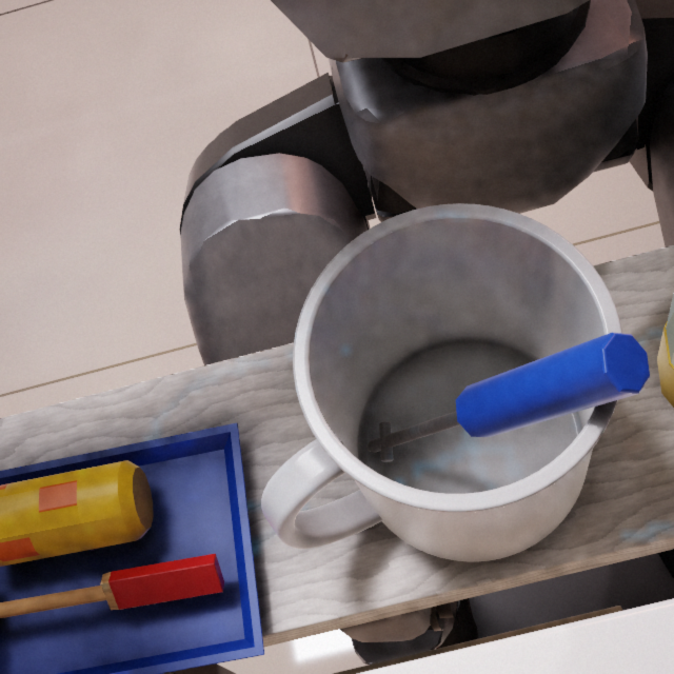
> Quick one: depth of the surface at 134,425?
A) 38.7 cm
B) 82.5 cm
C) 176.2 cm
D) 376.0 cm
A)
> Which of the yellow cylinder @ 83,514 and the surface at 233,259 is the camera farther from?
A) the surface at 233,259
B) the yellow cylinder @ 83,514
A)
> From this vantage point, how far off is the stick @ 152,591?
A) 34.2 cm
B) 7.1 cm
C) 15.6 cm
A)
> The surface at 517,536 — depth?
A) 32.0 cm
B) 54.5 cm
A)
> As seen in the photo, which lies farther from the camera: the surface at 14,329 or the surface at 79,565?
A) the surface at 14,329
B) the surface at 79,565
A)
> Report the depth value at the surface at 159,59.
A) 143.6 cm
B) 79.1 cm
A)
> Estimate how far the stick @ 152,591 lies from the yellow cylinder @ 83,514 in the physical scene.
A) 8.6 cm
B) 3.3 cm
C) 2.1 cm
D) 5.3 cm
B)
